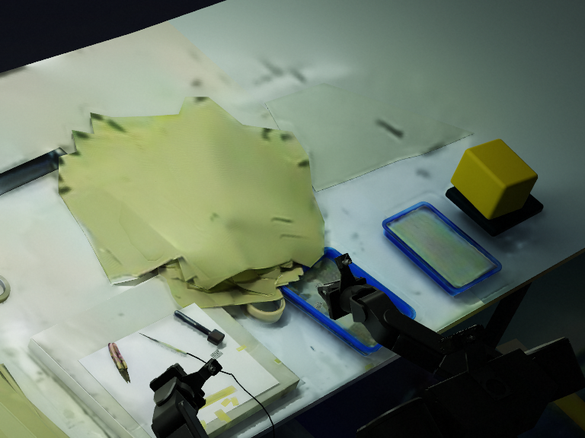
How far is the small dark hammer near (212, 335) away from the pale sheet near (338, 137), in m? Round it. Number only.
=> 0.9
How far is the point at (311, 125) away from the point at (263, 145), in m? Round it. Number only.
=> 0.2
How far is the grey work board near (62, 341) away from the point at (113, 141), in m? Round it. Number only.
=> 0.7
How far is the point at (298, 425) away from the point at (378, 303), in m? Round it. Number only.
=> 0.6
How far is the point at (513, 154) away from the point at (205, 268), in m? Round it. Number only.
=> 0.9
